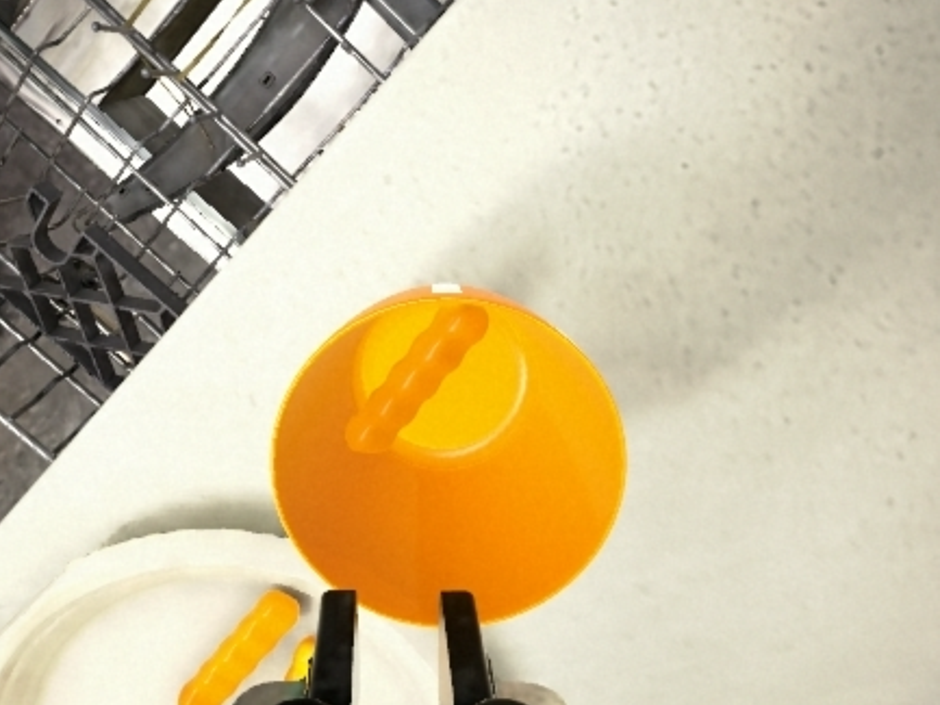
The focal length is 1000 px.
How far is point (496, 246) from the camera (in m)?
0.283
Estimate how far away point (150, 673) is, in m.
0.325
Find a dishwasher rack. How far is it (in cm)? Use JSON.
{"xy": [222, 142], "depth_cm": 59.5}
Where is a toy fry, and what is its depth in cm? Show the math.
Position in the image: (263, 634)
Edge pixels: (223, 642), (254, 669)
Apparent span = √((254 - 223)² + (669 - 642)²) = 41 px
Real span ≈ 1.3 cm
Depth = focal length · real span / apparent span = 1000 · 1.3 / 41 = 31.7 cm
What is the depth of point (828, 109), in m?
0.268
